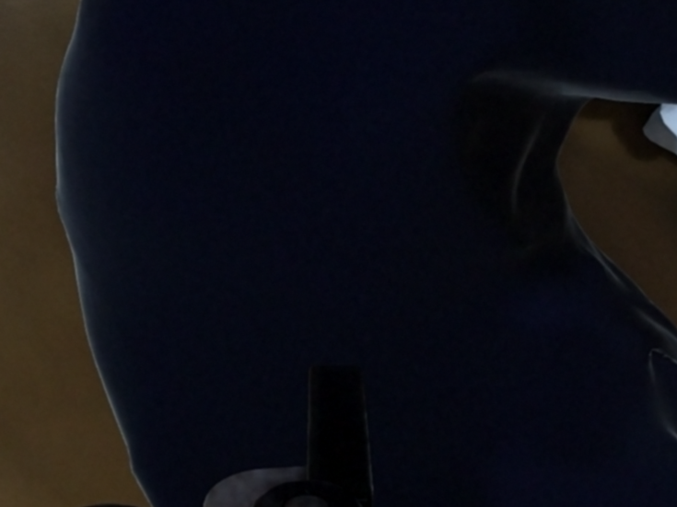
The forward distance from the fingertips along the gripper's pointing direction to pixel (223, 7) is 0.122 metres.
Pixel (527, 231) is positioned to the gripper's right.
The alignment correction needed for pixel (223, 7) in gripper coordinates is 0.054 metres left and 0.048 metres up.
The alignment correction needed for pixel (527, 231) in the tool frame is 0.025 metres right and 0.012 metres down.
